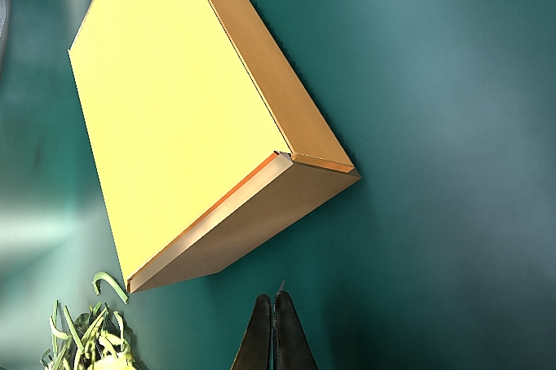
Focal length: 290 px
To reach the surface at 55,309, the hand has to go left.
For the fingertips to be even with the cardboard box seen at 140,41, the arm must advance 3.6 inches.
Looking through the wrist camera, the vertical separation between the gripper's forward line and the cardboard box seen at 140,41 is 2.8 inches up.
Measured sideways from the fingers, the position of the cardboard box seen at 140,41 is 2.6 inches to the left.
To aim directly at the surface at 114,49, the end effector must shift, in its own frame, up.
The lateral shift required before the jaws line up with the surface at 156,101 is 2.1 inches to the left.
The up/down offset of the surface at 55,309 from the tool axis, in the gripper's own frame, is 8.5 inches down.
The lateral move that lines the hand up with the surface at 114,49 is 3.5 inches to the left.
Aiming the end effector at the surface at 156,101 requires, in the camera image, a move up.
